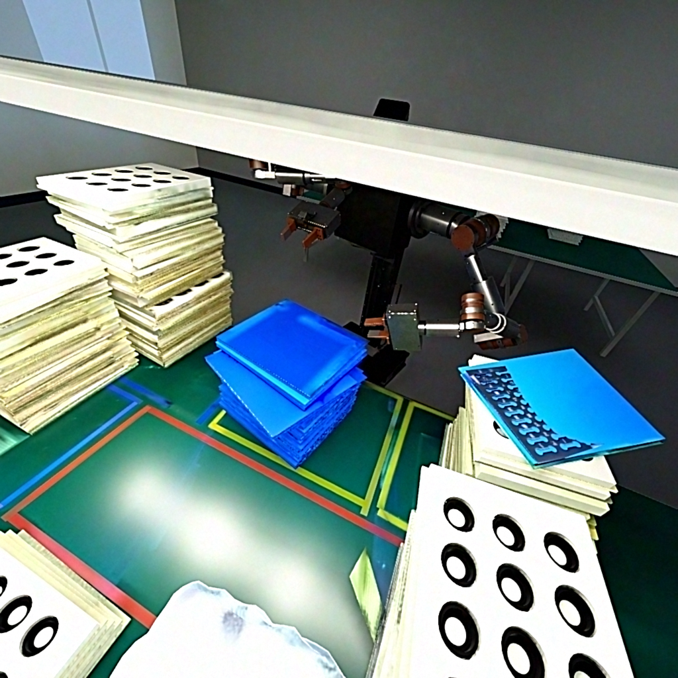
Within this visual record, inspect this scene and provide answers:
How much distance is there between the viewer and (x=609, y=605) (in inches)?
15.03

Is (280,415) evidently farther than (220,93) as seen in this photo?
Yes

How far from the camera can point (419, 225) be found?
3.737 feet

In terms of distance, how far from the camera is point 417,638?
1.108ft

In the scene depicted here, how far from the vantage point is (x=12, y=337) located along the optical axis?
2.441 feet

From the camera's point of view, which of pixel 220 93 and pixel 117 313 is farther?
pixel 117 313

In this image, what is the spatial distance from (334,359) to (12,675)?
749 mm

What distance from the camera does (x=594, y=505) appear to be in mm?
572

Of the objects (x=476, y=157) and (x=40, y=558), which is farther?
(x=40, y=558)

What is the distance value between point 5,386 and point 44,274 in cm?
29.9

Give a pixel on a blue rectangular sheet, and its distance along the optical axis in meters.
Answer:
(272, 339), 0.866 meters

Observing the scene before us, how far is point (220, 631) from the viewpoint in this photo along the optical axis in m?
0.458

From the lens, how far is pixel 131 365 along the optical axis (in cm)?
108.3

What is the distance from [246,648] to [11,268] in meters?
0.964

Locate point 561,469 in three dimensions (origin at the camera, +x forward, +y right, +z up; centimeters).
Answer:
(57.2, 41.0, -24.1)

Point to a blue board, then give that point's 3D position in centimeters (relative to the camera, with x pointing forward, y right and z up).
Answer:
(581, 420), at (64.8, 50.7, -17.1)

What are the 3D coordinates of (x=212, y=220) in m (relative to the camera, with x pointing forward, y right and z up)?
(1.019, -0.417, 0.391)

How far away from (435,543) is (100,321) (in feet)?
3.397

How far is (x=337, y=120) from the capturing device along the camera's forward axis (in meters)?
0.269
